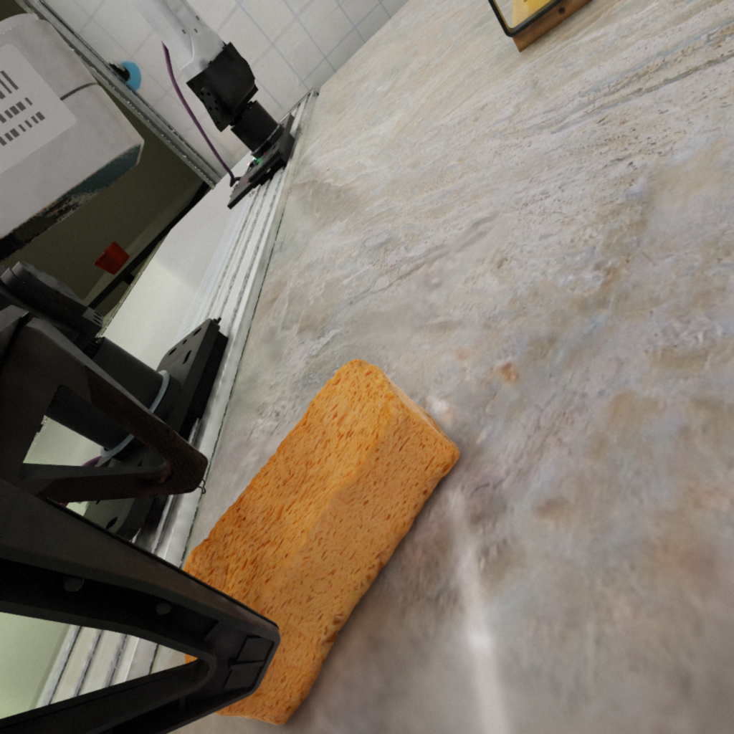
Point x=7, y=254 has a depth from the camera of 11.2 cm.
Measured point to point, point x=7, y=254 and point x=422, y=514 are 13.7 cm apart.
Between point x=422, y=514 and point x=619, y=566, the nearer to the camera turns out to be point x=619, y=566.
